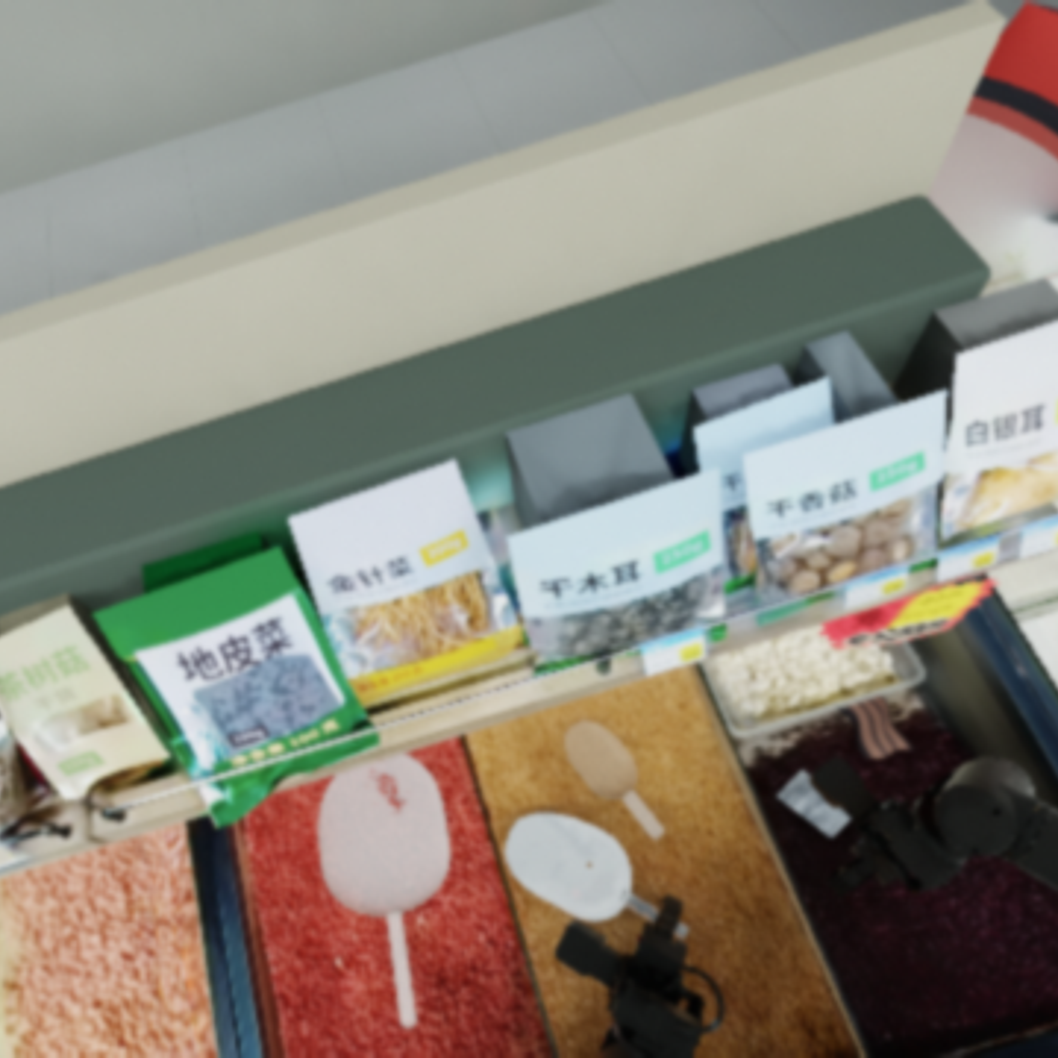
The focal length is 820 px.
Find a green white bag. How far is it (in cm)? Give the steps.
Position in the image: (265, 639)
Edge pixels: (187, 579), (276, 756)
Apparent size = sqrt((276 - 187)^2 + (756 - 579)^2) = 198 px
Physical size: about 21.8 cm
Distance from the camera = focal length * physical size / apparent size = 820 * 21.8 / 198 = 90.3 cm
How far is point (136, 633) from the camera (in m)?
0.883
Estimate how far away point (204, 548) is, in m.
0.934
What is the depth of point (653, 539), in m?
0.812
